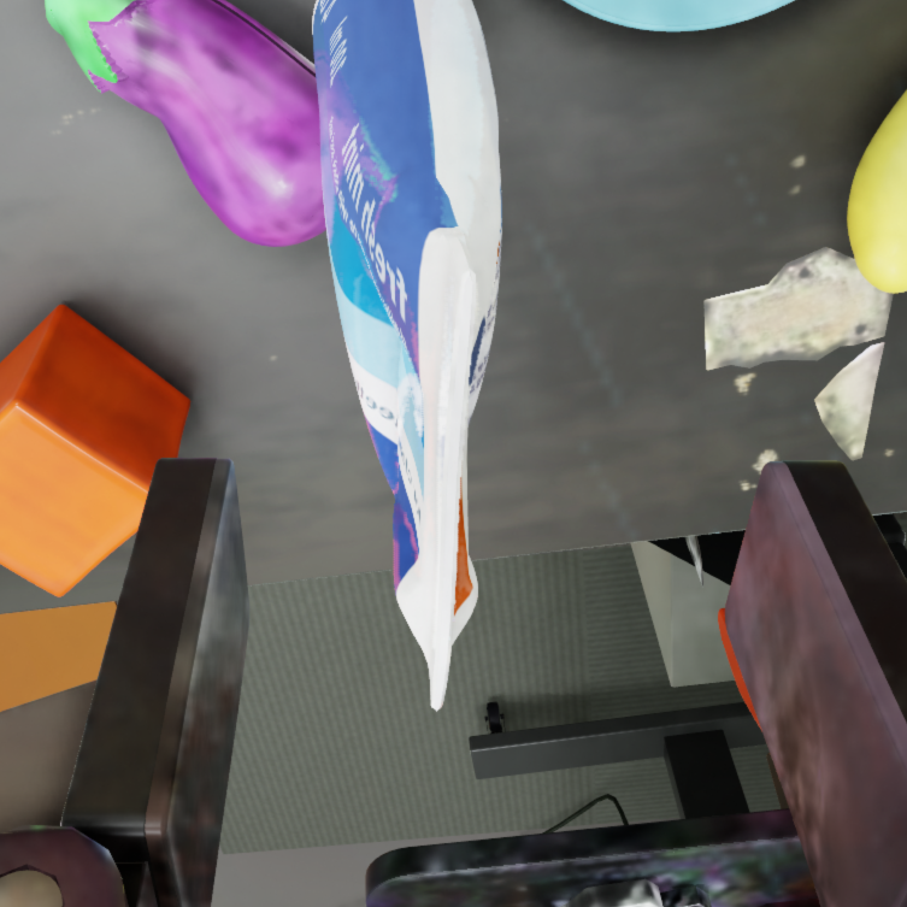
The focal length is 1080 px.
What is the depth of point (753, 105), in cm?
25.5
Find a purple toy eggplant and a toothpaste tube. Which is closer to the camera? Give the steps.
Purple toy eggplant: pixel (230, 81), depth ≈ 21.9 cm
Toothpaste tube: pixel (395, 123), depth ≈ 12.3 cm
Depths: 12.3 < 21.9
Closer: toothpaste tube
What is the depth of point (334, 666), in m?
1.499
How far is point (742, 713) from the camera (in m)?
1.435
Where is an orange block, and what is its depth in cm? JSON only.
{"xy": [66, 476], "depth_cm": 26.2}
